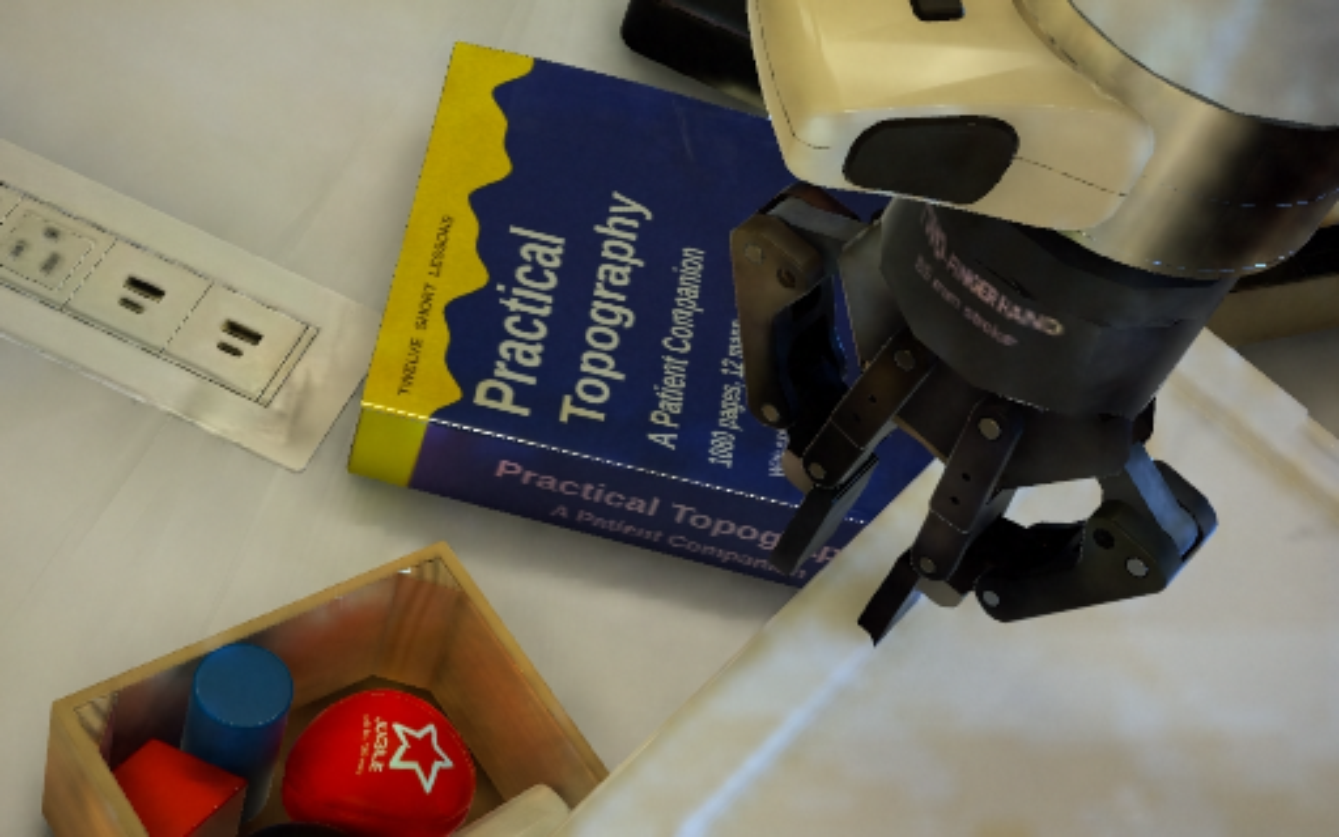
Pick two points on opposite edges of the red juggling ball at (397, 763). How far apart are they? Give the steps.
Physical size ≈ 5.5 cm
Edges: (285, 763), (473, 763)
Apparent size = 473 − 285 = 188 px
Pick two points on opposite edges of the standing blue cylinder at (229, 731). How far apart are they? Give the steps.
Physical size ≈ 3.0 cm
Edges: (185, 720), (282, 744)
Apparent size = √((282 − 185)² + (744 − 720)²) = 100 px
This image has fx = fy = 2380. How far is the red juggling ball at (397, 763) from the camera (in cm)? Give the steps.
Distance = focal length × physical size / apparent size = 2380 × 5.5 / 188 = 69.6 cm
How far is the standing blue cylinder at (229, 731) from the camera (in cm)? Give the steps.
Distance = focal length × physical size / apparent size = 2380 × 3.0 / 100 = 71.4 cm
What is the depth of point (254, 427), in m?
0.816
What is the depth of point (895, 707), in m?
0.623
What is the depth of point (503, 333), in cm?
81.6
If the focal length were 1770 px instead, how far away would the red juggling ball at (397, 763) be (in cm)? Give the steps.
Distance = focal length × physical size / apparent size = 1770 × 5.5 / 188 = 51.8 cm
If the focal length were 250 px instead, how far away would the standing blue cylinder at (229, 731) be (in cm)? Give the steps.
Distance = focal length × physical size / apparent size = 250 × 3.0 / 100 = 7.5 cm
